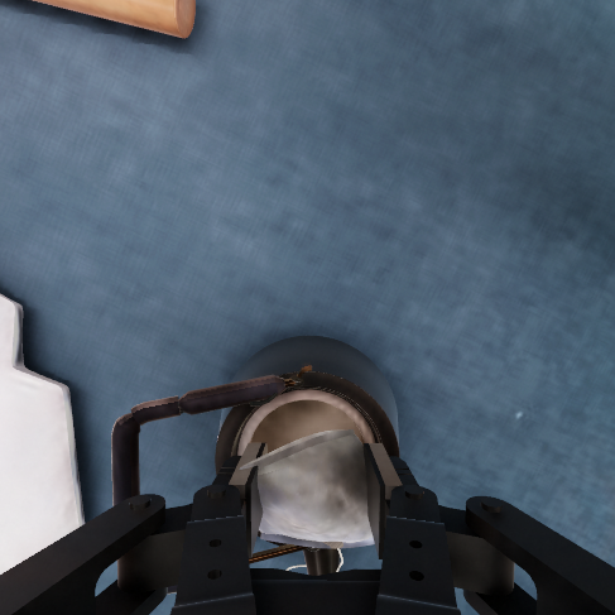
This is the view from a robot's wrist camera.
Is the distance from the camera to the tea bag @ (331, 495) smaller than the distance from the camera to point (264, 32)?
Yes.
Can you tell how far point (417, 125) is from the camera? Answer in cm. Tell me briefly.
It's 21.7 centimeters away.
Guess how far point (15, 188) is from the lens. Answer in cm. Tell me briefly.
Depth: 22.3 centimeters.
